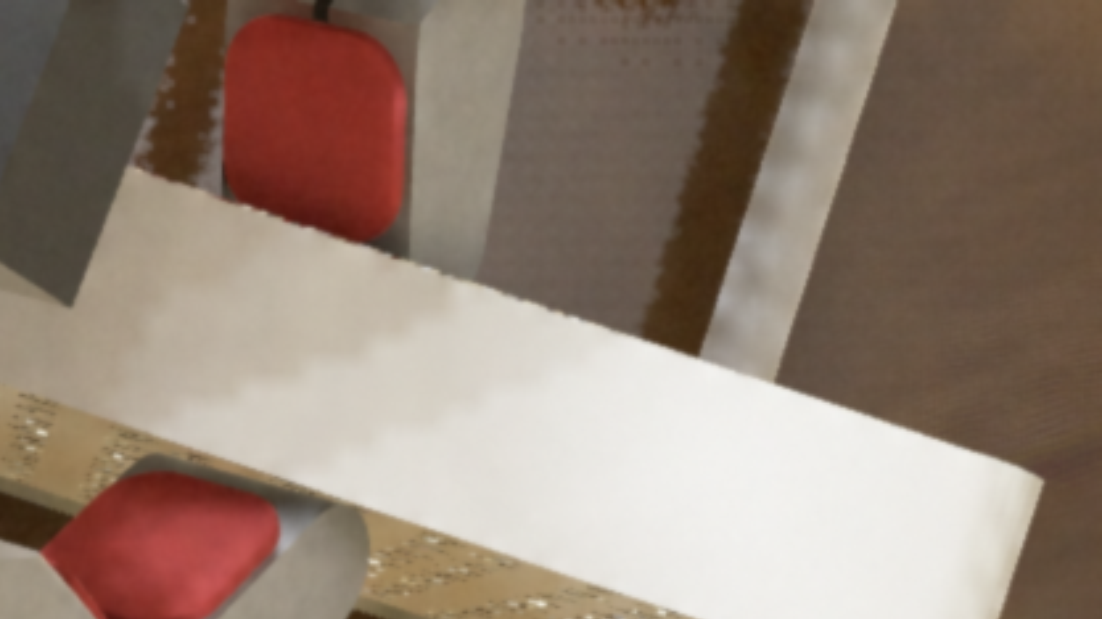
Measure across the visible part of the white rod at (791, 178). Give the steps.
Physical span ≈ 1.6 cm
Endpoints: (761, 169), (834, 192)
Span in pixels = √((834 - 761)² + (192 - 169)²) = 77 px
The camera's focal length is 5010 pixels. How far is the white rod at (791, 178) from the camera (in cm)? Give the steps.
Distance from the camera = focal length × physical span / span in pixels = 5010 × 1.6 / 77 = 104.1 cm
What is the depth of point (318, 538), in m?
0.713
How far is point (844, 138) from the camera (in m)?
1.024
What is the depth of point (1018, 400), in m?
1.091
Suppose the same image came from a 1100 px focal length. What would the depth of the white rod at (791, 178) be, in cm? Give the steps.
Distance from the camera = focal length × physical span / span in pixels = 1100 × 1.6 / 77 = 22.9 cm
